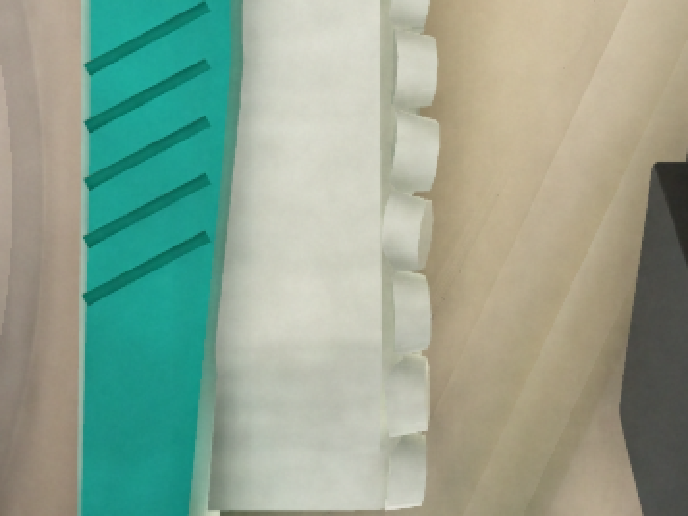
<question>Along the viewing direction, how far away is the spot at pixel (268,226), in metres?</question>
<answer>0.131m.</answer>
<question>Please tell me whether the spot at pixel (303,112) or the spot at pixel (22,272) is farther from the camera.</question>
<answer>The spot at pixel (22,272).</answer>
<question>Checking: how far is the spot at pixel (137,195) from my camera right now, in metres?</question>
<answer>0.128m.</answer>
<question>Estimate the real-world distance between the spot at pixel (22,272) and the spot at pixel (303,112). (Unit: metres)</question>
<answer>0.233m.</answer>
